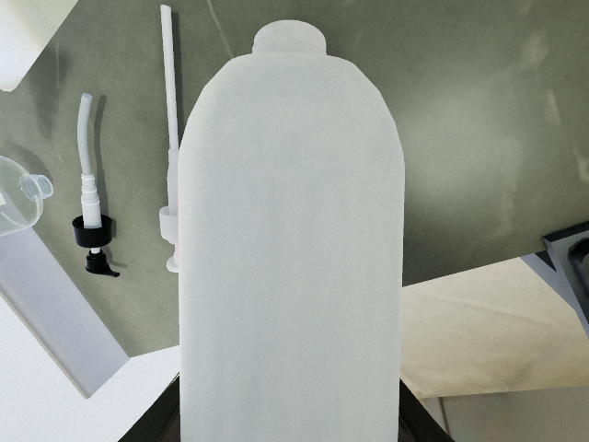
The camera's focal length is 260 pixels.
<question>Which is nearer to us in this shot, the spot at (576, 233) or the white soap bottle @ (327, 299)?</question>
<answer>The white soap bottle @ (327, 299).</answer>
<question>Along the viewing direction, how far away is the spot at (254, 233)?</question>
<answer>3.8 cm.</answer>
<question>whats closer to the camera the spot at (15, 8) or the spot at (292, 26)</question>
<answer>The spot at (292, 26).</answer>
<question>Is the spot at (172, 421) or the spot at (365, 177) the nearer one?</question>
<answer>The spot at (365, 177).</answer>
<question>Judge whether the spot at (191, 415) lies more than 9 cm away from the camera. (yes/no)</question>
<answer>No.</answer>
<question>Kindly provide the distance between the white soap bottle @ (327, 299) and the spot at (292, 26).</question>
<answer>7.3 cm.</answer>
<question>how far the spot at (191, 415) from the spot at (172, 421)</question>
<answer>2.2 cm.</answer>
